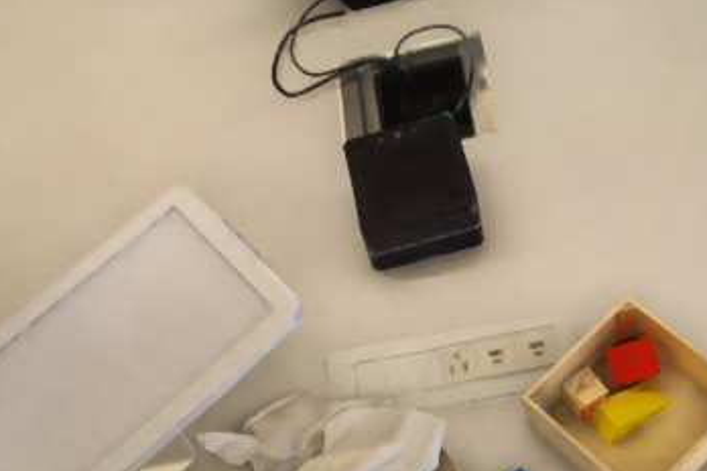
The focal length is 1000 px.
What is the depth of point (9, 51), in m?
1.29
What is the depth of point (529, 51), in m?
1.09
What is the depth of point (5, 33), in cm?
130.5
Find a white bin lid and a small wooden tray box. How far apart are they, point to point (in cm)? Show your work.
White bin lid: pixel (161, 333), depth ≈ 88.1 cm
Small wooden tray box: pixel (705, 386), depth ≈ 85.3 cm
Gap across the image ≈ 47.4 cm
Depth gap = 88.1 - 85.3 = 2.8 cm
Straight-line distance = √(gap across the image² + depth gap²) = √(47.4² + 2.8²) = 47.5 cm
